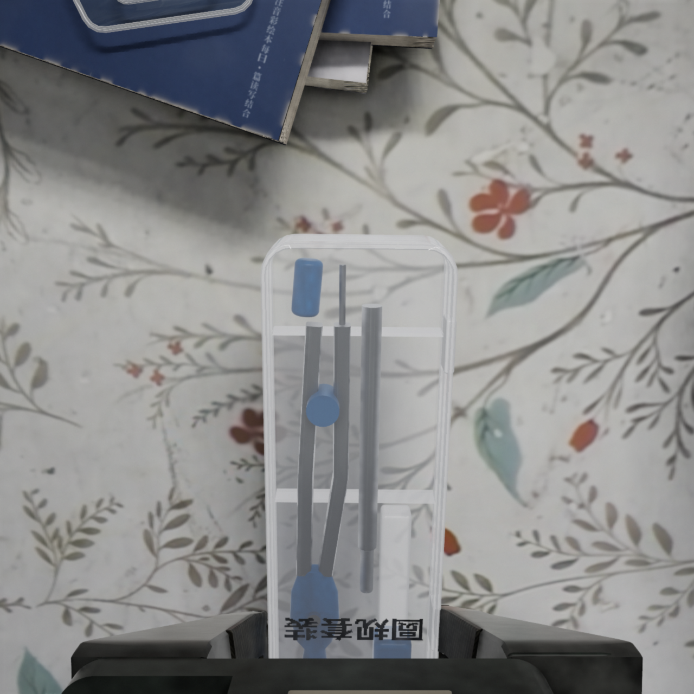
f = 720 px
### Does the gap between the lens and the spot at pixel (666,511) exceed 10 in?
nope

### The spot at pixel (145,180) — depth (inches)?
Roughly 8 in from the viewpoint.

### the depth at the spot at pixel (235,510) (inches)?
The spot at pixel (235,510) sits about 8 in away.

### Say the depth of the spot at pixel (50,451). Report lengths in inches.
Roughly 8 in.

### Along the viewing direction, how far away is the spot at pixel (199,656) (inches)?
It's 4 in away.

### How far are the spot at pixel (154,603) and the spot at pixel (666,511) from each other (inches)?
approx 6 in

### How far into the scene is the spot at pixel (115,471), counting from the camera (inches)?
Approximately 8 in.

